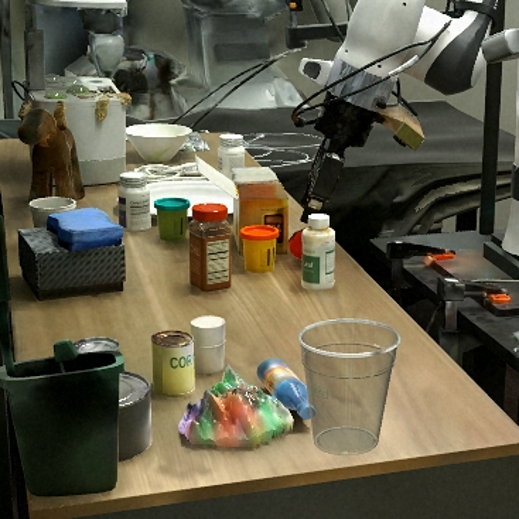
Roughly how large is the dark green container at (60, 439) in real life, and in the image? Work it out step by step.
True span ≈ 13.2 cm
Edges: (59, 340), (71, 494)
Span in pixels = √((71 − 59)² + (494 − 340)²) = 154 px
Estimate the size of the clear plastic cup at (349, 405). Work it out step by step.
True span ≈ 13.0 cm
Edges: (349, 318), (349, 455)
Span in pixels = 455 − 318 = 137 px
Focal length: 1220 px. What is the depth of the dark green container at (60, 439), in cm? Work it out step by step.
Distance from the camera = focal length × true span ÷ span in pixels = 1220 × 13.2 ÷ 154 = 104.6 cm
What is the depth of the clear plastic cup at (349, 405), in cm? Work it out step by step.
Distance from the camera = focal length × true span ÷ span in pixels = 1220 × 13.0 ÷ 137 = 115.8 cm
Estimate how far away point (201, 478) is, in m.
1.071
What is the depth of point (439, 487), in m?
1.148
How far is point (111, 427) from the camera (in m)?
1.027
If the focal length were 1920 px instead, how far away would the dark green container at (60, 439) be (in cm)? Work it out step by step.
Distance from the camera = focal length × true span ÷ span in pixels = 1920 × 13.2 ÷ 154 = 164.6 cm
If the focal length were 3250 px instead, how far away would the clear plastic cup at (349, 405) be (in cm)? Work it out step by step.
Distance from the camera = focal length × true span ÷ span in pixels = 3250 × 13.0 ÷ 137 = 308.4 cm
